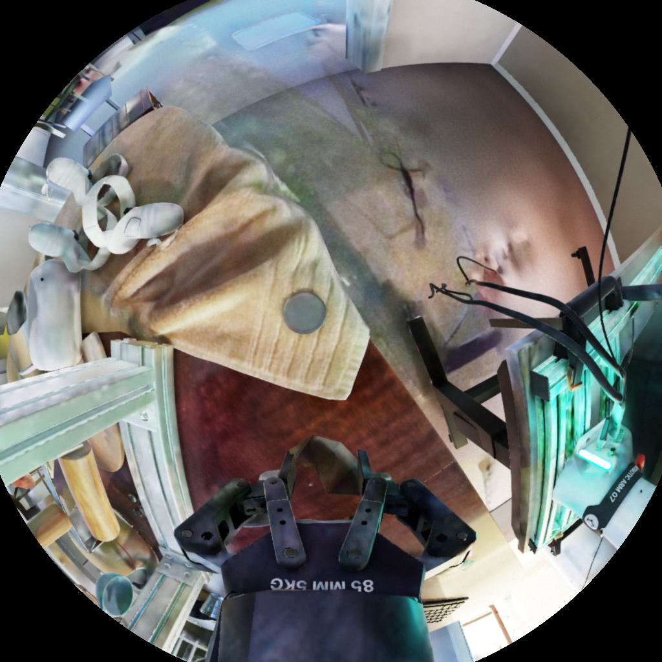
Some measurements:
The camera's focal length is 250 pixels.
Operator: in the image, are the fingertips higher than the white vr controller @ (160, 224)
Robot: no
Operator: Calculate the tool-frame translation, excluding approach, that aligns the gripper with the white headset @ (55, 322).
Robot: 38.3 centimetres left, 10.8 centimetres up
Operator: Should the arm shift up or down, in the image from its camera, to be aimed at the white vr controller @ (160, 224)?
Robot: up
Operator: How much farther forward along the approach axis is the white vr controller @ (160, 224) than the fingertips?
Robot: 5.0 centimetres
